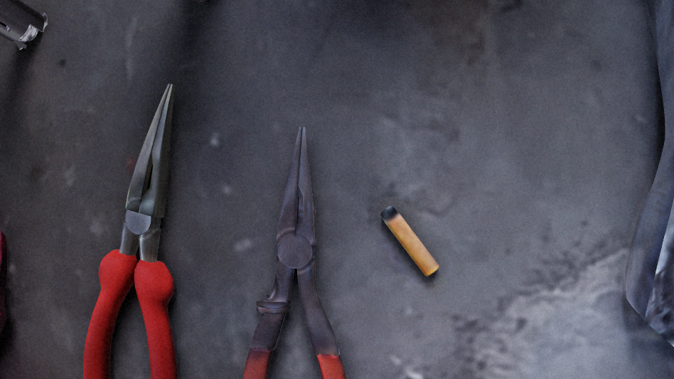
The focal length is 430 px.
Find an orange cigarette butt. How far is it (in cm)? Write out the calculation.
Pixel: (428, 259)
Endpoints: (385, 209), (433, 272)
Span in pixels = √((433 − 385)² + (272 − 209)²) = 79 px
Real span ≈ 3.7 cm
Distance from the camera = focal length × real span / span in pixels = 430 × 3.7 / 79 = 20.1 cm
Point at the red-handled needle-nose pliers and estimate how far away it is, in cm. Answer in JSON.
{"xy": [289, 252], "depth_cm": 18.5}
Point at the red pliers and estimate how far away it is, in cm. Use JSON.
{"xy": [127, 272], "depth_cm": 17.7}
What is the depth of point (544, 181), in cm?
20.3
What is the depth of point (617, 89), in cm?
21.0
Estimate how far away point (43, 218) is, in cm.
18.9
